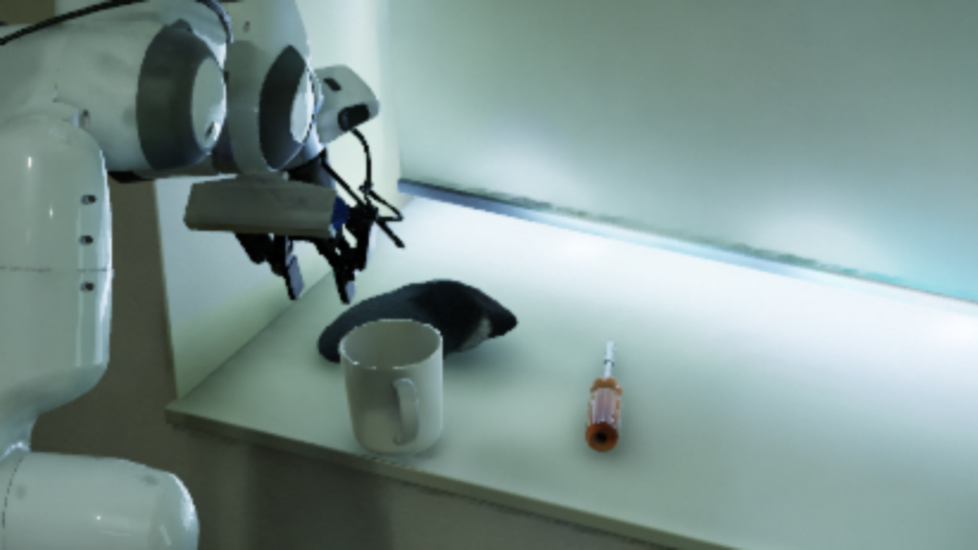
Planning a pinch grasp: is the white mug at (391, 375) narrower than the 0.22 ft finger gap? no
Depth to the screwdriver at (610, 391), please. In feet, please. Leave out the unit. 14
